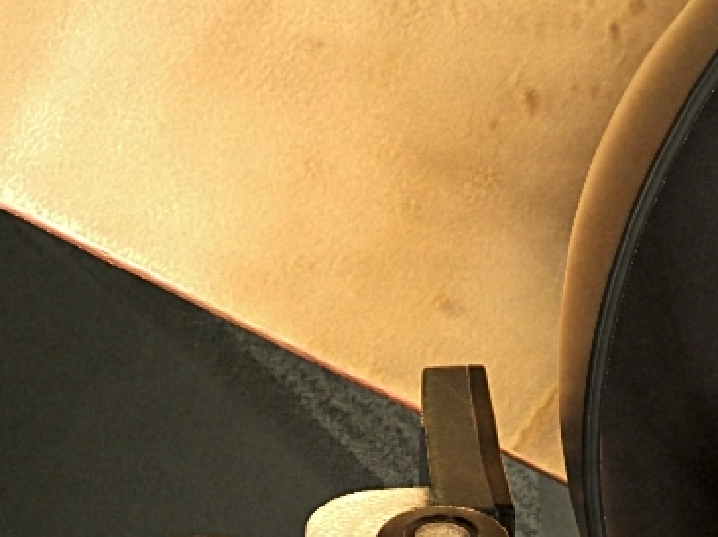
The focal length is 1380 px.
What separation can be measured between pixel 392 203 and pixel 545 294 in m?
0.033

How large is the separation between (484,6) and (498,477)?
0.374 ft

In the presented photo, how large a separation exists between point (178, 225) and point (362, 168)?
0.032 meters

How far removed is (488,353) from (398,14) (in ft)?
0.205

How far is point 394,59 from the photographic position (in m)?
0.224

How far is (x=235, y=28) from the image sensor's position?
21.7cm

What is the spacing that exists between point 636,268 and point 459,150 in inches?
1.48

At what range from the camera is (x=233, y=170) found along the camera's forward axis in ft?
0.736

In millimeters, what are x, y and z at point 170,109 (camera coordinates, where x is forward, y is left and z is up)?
(219, 30, 25)

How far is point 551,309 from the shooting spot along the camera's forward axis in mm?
244

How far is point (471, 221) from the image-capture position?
236 mm

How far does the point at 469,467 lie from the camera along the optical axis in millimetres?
133

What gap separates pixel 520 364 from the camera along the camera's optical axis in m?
0.246

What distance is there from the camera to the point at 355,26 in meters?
0.221

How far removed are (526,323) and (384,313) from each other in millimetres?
26

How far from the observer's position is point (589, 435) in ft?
0.581

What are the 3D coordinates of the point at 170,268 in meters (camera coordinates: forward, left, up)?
(0.227, 0.031, 0.000)

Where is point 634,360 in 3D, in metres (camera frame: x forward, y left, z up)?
(0.242, -0.048, -0.016)
